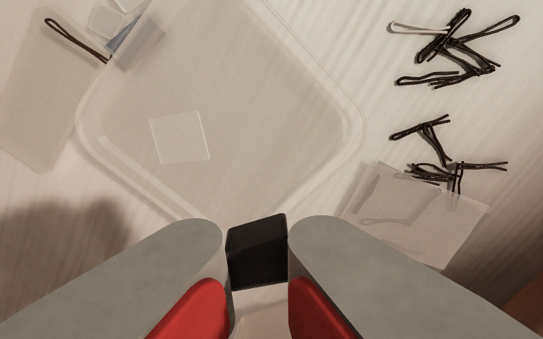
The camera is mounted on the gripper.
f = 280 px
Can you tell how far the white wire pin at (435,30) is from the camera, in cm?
16.2 cm
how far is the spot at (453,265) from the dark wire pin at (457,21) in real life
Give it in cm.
18.2 cm
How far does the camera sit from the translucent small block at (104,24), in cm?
15.8 cm
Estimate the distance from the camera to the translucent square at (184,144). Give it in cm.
18.1 cm
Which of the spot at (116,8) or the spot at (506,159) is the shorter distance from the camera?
The spot at (116,8)
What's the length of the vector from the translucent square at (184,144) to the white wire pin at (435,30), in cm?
16.6 cm
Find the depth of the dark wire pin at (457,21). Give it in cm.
16.0 cm
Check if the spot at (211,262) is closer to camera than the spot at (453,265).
Yes
